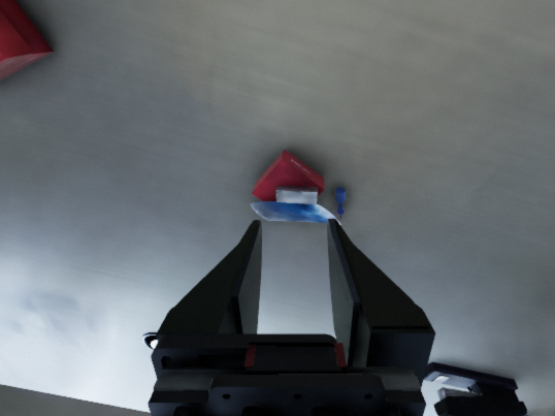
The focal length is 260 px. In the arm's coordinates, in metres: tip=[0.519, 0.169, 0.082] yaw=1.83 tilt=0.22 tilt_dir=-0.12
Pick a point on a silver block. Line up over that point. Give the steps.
Silver block: pixel (307, 195)
Where the gripper would land: (299, 203)
Gap right in the picture ≈ 0.006 m
Gap up in the picture ≈ 0.008 m
Picture right, in the arm's axes = (cos(yaw), sin(yaw)) = (cos(1.83), sin(1.83)) = (-0.256, 0.967)
Picture up, in the arm's axes = (-sin(yaw), cos(yaw)) = (-0.967, -0.256)
Move = gap right · picture right + gap up · picture up = 0.006 · (-0.256, 0.967) + 0.008 · (-0.967, -0.256) = (-0.009, 0.004) m
Target = tip + move = (0.519, 0.169) + (-0.009, 0.004) = (0.510, 0.173) m
Distance to move = √((-0.009)² + 0.004²) = 0.010 m
Already lined up (within 0.02 m)? 0.010 < 0.02, so yes
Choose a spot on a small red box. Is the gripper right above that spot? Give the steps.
Small red box: pixel (291, 174)
Where the gripper would land: (299, 203)
Gap right in the picture ≈ -0.006 m
Gap up in the picture ≈ 0.021 m
Picture right, in the arm's axes = (cos(yaw), sin(yaw)) = (cos(1.83), sin(1.83)) = (-0.256, 0.967)
Picture up, in the arm's axes = (-sin(yaw), cos(yaw)) = (-0.967, -0.256)
Move = gap right · picture right + gap up · picture up = -0.006 · (-0.256, 0.967) + 0.021 · (-0.967, -0.256) = (-0.019, -0.011) m
Target = tip + move = (0.519, 0.169) + (-0.019, -0.011) = (0.500, 0.158) m
Distance to move = √((-0.019)² + (-0.011)²) = 0.022 m
Lined up (within 0.02 m)? 0.022 ≥ 0.02, so no
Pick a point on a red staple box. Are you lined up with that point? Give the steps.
Red staple box: pixel (26, 29)
Where the gripper would land: (299, 203)
Gap right in the picture ≈ -0.168 m
Gap up in the picture ≈ 0.110 m
Picture right, in the arm's axes = (cos(yaw), sin(yaw)) = (cos(1.83), sin(1.83)) = (-0.256, 0.967)
Picture up, in the arm's axes = (-sin(yaw), cos(yaw)) = (-0.967, -0.256)
Move = gap right · picture right + gap up · picture up = -0.168 · (-0.256, 0.967) + 0.110 · (-0.967, -0.256) = (-0.063, -0.191) m
Target = tip + move = (0.519, 0.169) + (-0.063, -0.191) = (0.456, -0.022) m
Distance to move = √((-0.063)² + (-0.191)²) = 0.201 m
Lined up (within 0.02 m)? 0.201 ≥ 0.02, so no
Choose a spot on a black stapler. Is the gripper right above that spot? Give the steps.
Black stapler: pixel (498, 405)
Where the gripper would land: (299, 203)
Gap right in the picture ≈ 0.259 m
Gap up in the picture ≈ -0.296 m
Picture right, in the arm's axes = (cos(yaw), sin(yaw)) = (cos(1.83), sin(1.83)) = (-0.256, 0.967)
Picture up, in the arm's axes = (-sin(yaw), cos(yaw)) = (-0.967, -0.256)
Move = gap right · picture right + gap up · picture up = 0.259 · (-0.256, 0.967) + (-0.296) · (-0.967, -0.256) = (0.220, 0.326) m
Target = tip + move = (0.519, 0.169) + (0.220, 0.326) = (0.739, 0.495) m
Distance to move = √(0.220² + 0.326²) = 0.393 m
Lined up (within 0.02 m)? 0.393 ≥ 0.02, so no
